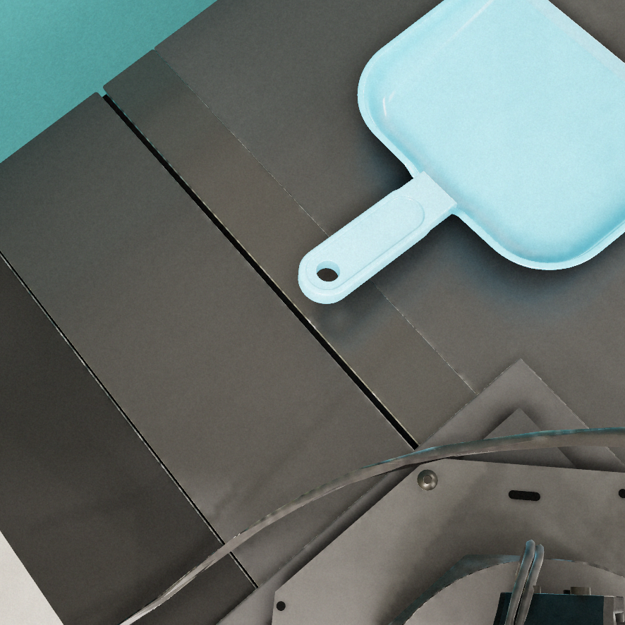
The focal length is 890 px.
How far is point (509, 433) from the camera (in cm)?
38.4
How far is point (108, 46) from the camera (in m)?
0.649
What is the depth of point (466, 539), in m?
0.368
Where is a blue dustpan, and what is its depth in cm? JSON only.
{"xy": [488, 71], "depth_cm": 45.0}
